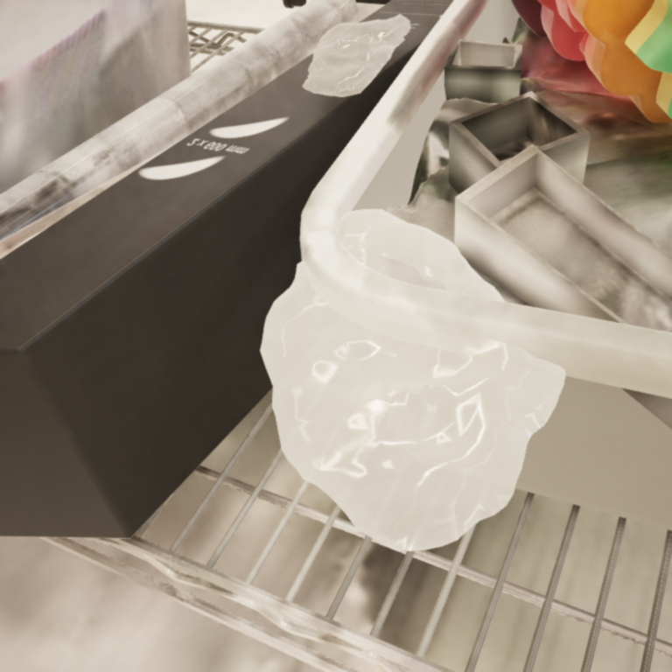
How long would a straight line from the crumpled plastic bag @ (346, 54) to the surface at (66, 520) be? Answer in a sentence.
Measured point to point, the crumpled plastic bag @ (346, 54) and the surface at (66, 520) are 249 millimeters apart.
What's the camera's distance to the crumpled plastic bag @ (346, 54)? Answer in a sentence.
Measured from the camera, the crumpled plastic bag @ (346, 54) is 355 millimeters away.
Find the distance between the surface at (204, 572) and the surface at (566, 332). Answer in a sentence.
distance from the surface at (204, 572) to the surface at (566, 332) is roughly 195 millimeters
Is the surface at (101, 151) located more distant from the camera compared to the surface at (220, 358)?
yep
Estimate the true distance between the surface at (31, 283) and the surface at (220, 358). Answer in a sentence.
Going straight from the surface at (31, 283) to the surface at (220, 358) covers 90 millimeters.
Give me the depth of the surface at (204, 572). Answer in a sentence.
Measured from the camera, the surface at (204, 572) is 324 millimeters away.
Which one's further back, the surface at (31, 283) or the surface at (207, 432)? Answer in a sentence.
Comparing how far the surface at (31, 283) and the surface at (207, 432) are from the camera, the farther is the surface at (207, 432).
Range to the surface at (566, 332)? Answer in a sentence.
The surface at (566, 332) sits 218 millimeters from the camera.
